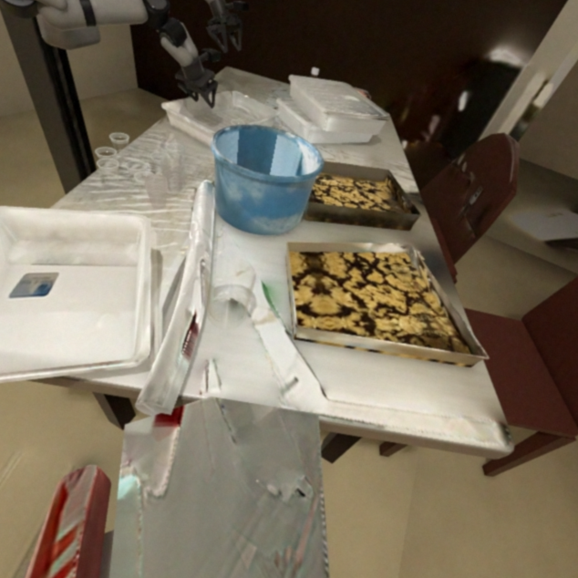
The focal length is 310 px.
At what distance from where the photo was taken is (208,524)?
1.145ft

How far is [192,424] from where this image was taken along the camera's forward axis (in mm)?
415

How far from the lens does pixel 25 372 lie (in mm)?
383

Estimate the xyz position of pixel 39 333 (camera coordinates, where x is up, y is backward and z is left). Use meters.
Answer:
(-0.066, -0.474, 0.379)

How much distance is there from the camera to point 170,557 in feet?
1.067

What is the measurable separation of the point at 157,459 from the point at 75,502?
85 millimetres

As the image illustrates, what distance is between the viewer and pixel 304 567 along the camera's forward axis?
1.118 ft

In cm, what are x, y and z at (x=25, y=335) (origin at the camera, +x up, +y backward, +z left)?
(-6.9, -46.6, 39.5)

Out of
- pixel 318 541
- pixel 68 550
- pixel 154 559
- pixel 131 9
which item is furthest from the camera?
pixel 131 9

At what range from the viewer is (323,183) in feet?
3.080

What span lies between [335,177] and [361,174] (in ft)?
0.301

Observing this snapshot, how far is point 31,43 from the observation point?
37.94 inches

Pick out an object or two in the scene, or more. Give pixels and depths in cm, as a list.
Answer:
- blue bucket (258, 187): 63.7 cm
- rectangular tray (419, 326): 61.9 cm

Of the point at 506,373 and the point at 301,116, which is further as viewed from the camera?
the point at 301,116

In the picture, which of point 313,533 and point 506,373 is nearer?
point 313,533

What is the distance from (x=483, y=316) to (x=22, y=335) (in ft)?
4.353

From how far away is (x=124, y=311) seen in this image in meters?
0.528

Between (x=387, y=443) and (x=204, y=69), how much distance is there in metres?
1.380
